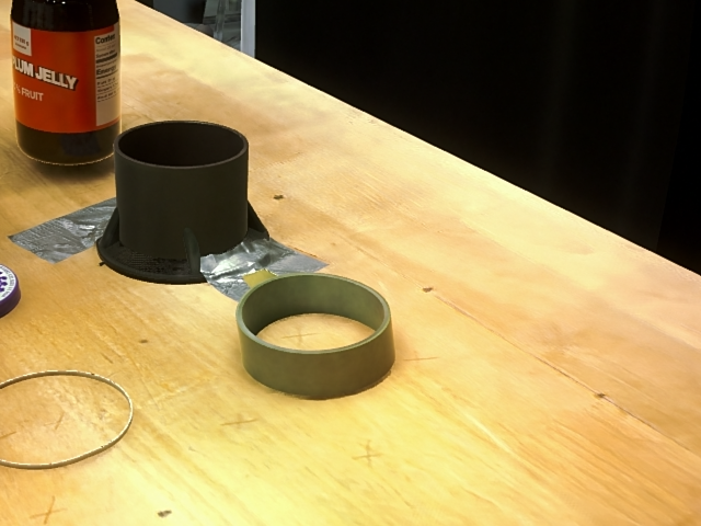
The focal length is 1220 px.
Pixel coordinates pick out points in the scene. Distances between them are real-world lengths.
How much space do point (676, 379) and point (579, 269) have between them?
0.408 ft

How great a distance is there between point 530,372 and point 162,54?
0.56 metres

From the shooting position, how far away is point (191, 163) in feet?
2.54

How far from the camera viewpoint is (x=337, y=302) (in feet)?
2.24

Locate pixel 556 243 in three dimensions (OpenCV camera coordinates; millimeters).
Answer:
(131, -12, 776)

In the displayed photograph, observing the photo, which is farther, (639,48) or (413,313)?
(639,48)

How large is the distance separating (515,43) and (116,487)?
2.484ft

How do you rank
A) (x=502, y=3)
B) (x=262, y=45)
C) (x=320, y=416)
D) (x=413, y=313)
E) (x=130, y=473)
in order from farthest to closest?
(x=262, y=45) → (x=502, y=3) → (x=413, y=313) → (x=320, y=416) → (x=130, y=473)

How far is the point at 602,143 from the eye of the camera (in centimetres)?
109.3

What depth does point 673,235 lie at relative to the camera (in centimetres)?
121.8

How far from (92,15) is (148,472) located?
0.35 metres

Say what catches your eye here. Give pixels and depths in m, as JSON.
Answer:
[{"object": "rubber band", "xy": [46, 465], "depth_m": 0.555}]

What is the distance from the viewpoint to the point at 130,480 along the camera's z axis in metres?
0.55

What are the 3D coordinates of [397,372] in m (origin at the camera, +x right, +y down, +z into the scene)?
(0.024, 0.057, 0.638)

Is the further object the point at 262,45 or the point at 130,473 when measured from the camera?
the point at 262,45

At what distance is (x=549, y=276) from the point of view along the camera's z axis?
73.6cm

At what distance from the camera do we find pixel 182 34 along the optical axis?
1.13 metres

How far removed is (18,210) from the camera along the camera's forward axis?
2.599 ft
